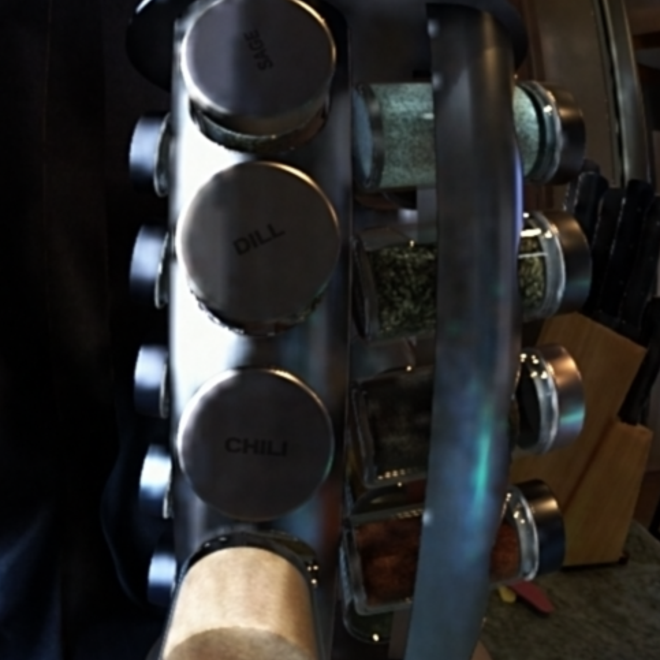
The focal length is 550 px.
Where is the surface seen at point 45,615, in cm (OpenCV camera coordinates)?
(-15.0, 15.6, 23.8)

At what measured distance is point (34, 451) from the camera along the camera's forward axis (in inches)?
10.97

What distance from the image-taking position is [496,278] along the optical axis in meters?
0.180

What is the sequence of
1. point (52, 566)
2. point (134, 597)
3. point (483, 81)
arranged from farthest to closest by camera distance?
point (134, 597) > point (52, 566) > point (483, 81)

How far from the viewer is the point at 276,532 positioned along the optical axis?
174 millimetres

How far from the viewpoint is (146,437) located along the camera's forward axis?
14.04 inches

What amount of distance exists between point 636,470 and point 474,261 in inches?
12.48

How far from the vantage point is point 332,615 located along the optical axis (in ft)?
0.686

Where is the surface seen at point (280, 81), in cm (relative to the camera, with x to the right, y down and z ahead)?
(-1.2, -6.8, 13.9)

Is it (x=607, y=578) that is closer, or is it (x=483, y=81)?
(x=483, y=81)

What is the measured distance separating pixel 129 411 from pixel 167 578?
141mm

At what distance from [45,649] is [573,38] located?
0.876m

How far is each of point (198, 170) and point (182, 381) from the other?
7.0 cm

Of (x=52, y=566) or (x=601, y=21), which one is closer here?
(x=52, y=566)

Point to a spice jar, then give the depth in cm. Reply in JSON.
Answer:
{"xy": [242, 242], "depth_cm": 14.0}

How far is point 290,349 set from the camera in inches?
6.68

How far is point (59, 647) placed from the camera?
0.232 metres

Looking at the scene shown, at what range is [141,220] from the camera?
376mm
